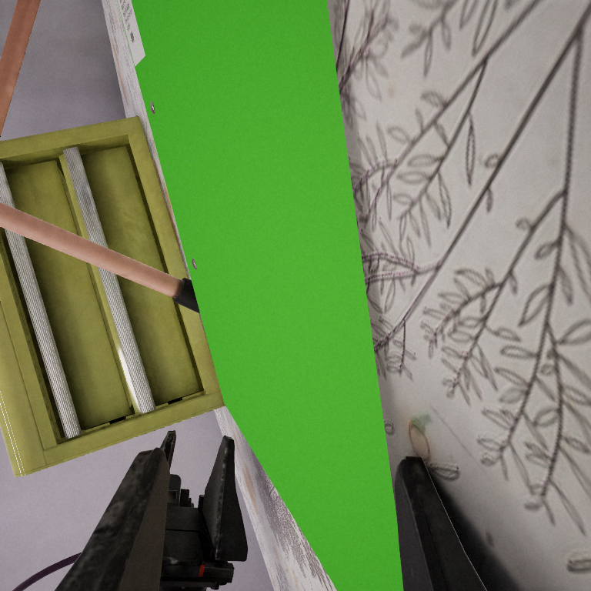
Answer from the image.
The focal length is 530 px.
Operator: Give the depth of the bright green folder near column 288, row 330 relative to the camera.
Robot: About 174 millimetres.
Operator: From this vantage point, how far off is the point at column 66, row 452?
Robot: About 442 millimetres.
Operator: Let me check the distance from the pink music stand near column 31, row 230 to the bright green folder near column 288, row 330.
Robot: About 213 millimetres.
